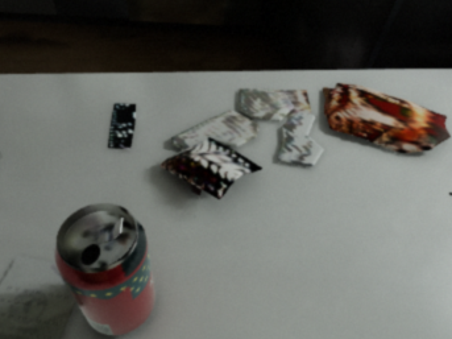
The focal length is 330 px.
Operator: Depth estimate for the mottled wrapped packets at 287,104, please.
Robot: 55.4 cm
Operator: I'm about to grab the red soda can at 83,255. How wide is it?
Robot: 6.4 cm
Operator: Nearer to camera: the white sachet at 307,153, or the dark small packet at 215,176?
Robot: the dark small packet
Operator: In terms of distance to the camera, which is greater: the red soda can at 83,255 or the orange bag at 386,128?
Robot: the orange bag
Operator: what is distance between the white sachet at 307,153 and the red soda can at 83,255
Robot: 35.4 cm
